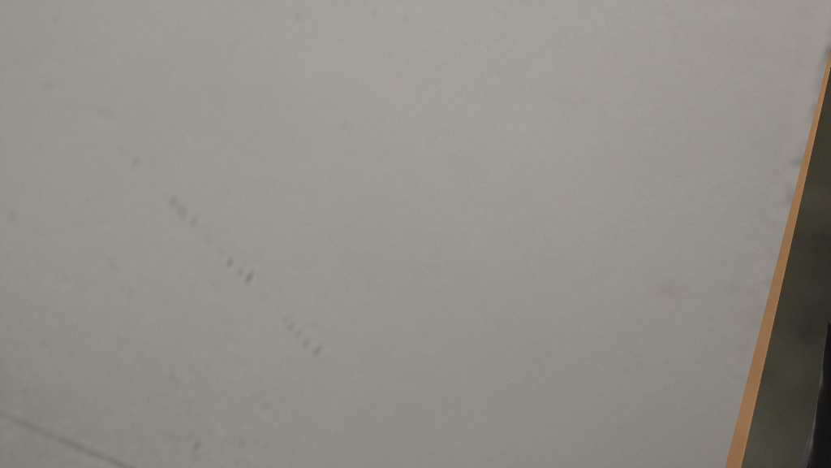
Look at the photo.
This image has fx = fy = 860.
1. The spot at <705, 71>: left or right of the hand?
Right.
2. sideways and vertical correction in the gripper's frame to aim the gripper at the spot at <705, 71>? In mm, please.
Right: 119 mm, down: 13 mm.
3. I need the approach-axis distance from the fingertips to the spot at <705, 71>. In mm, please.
211 mm.
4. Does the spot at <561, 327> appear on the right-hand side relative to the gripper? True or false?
True.
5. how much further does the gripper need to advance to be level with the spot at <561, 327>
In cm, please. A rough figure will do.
13 cm.
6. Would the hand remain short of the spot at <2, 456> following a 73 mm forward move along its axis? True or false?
True.
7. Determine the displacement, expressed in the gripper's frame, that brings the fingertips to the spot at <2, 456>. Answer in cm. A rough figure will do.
Left: 12 cm, down: 10 cm, forward: 10 cm.
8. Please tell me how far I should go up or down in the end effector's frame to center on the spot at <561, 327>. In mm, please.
Down: 78 mm.
